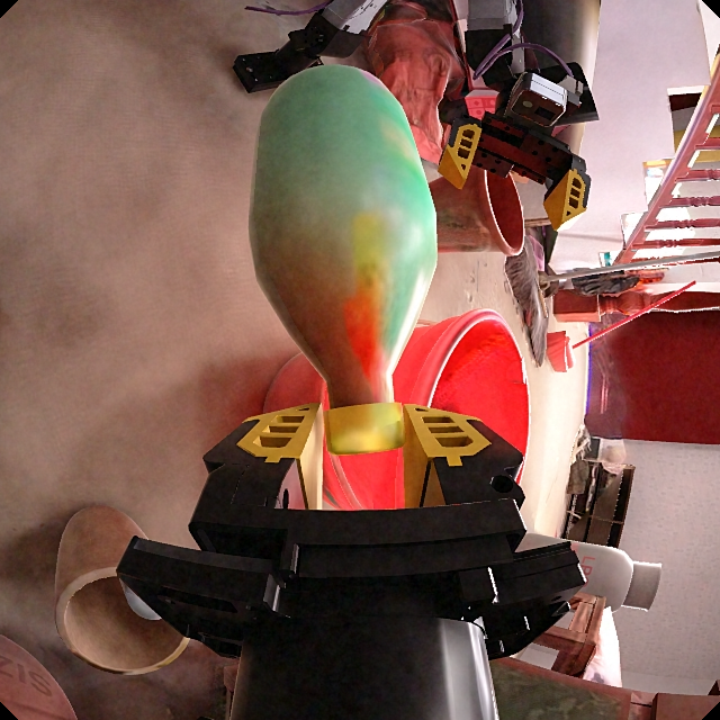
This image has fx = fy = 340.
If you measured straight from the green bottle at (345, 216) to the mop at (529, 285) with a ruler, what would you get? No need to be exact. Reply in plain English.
Just about 131 cm.
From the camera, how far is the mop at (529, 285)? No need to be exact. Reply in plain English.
The camera is 121 cm from the mop at (529, 285).
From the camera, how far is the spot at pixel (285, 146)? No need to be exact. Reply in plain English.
Roughly 12 cm.
